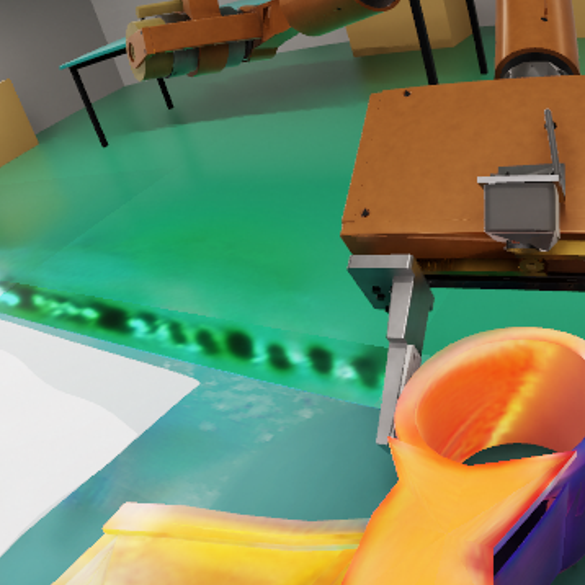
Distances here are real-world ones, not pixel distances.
* **point-to-point distance the point at (335,376)–the point at (175,299):** 0.79 m
* **lens-to-point at (414,324) distance:** 0.23 m
* **camera-to-point at (290,294) distance:** 1.87 m
